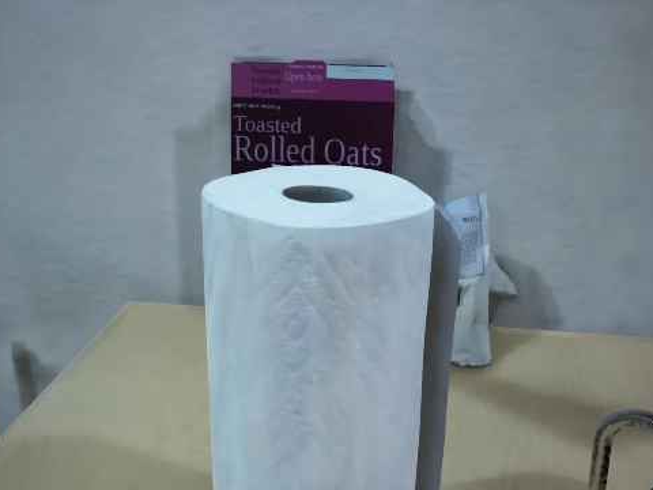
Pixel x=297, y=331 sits 49.8 cm from the camera.
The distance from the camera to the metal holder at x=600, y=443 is 28.1 cm.
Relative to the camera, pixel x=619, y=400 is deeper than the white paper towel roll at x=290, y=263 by 44.7 cm.
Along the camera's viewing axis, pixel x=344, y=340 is 50.4 cm out.
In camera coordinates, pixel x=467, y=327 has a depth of 99.5 cm.
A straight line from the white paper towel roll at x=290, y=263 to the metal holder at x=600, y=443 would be 23.6 cm long.
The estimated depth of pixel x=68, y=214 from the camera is 115.2 cm.
